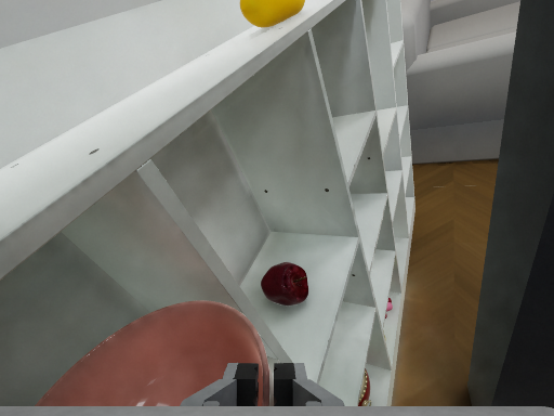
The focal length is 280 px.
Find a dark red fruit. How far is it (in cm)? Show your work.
Location: (281, 278)
Edges: (261, 284), (308, 284)
Span in the image = 308 - 261 = 47 px
Actual span ≈ 7.6 cm
Depth = focal length * actual span / span in the image = 280 * 7.6 / 47 = 45.3 cm
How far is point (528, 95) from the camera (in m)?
0.285
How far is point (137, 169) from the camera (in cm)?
15.0
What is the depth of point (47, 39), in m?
0.273
